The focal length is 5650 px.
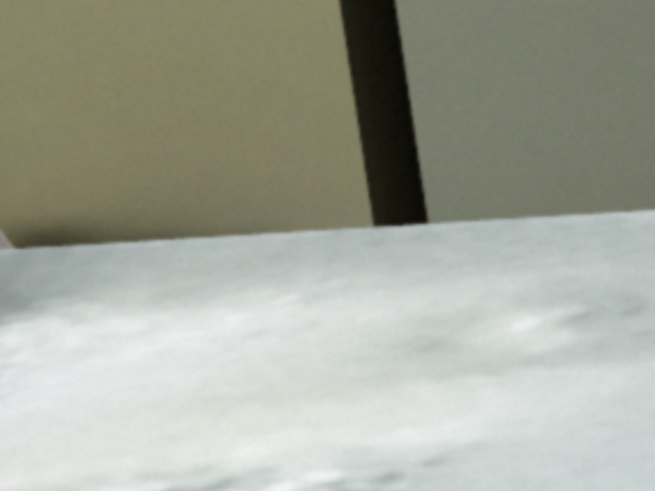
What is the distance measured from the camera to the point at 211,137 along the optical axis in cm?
119.8

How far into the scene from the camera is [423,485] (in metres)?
0.892

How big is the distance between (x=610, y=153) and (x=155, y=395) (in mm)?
242

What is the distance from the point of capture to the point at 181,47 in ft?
3.911

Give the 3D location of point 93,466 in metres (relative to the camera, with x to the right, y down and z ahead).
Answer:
(-0.038, 0.036, 0.922)

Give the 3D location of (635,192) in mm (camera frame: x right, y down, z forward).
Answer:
(64, -11, 1174)

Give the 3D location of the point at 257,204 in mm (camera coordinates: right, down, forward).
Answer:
(-15, -9, 1201)

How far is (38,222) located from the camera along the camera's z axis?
121.2cm

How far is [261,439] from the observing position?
0.923 metres

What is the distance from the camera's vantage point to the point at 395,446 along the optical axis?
91.1 centimetres

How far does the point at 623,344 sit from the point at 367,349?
0.046 m

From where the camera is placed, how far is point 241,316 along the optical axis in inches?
38.69

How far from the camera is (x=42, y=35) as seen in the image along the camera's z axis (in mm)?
1197

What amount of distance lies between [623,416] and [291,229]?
300 mm

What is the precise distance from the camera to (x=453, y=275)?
98.7 cm
